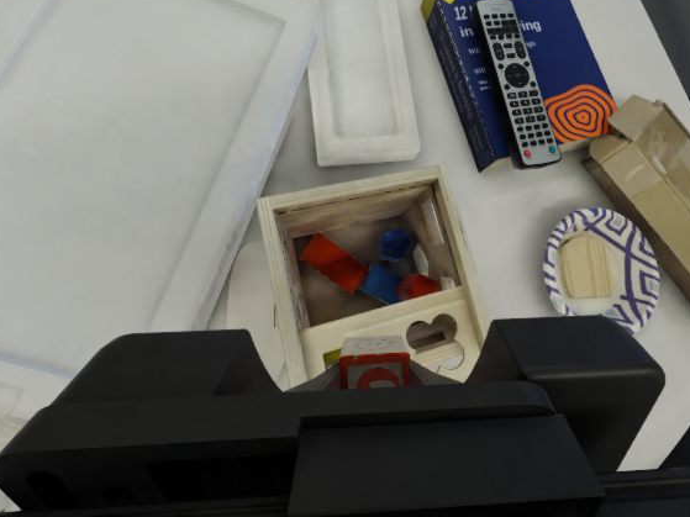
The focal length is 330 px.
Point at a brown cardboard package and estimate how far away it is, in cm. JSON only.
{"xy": [638, 184], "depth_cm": 37.4}
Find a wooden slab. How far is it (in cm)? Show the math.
Position in the image: (579, 258)
Endpoints: (580, 235), (589, 298)
Apparent size = √((589 − 580)² + (298 − 235)²) = 64 px
Physical size ≈ 7.5 cm
Distance = focal length × physical size / apparent size = 330 × 7.5 / 64 = 38.7 cm
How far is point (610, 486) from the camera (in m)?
0.036
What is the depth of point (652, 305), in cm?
38.1
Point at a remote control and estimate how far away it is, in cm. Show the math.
Position in the image: (495, 25)
Endpoints: (491, 89), (536, 76)
Apparent size = √((536 − 491)² + (89 − 76)²) = 47 px
Physical size ≈ 5.2 cm
Distance = focal length × physical size / apparent size = 330 × 5.2 / 47 = 36.5 cm
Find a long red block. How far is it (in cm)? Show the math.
Position in the image: (349, 280)
Endpoints: (308, 244), (360, 282)
Apparent size = √((360 − 308)² + (282 − 244)²) = 64 px
Physical size ≈ 6.1 cm
Distance = focal length × physical size / apparent size = 330 × 6.1 / 64 = 31.5 cm
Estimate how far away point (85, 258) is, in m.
0.217
